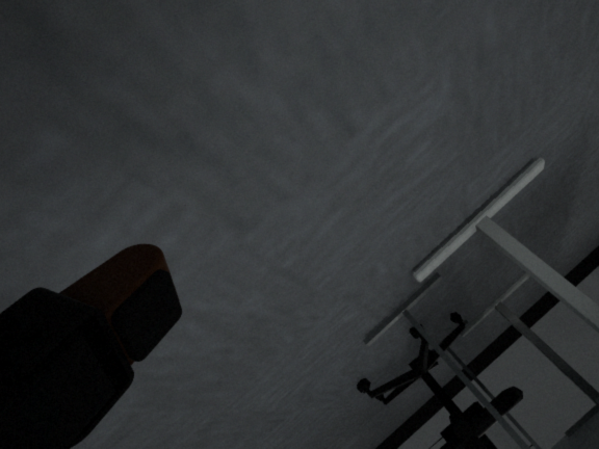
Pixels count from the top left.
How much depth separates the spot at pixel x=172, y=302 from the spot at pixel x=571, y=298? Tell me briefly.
0.9 m behind.
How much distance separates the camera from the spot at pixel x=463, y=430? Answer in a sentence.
The spot at pixel x=463, y=430 sits about 1.5 m away.
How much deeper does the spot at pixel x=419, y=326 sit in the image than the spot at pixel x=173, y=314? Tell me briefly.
1.3 m, approximately.
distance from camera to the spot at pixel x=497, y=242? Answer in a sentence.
Its depth is about 1.2 m.
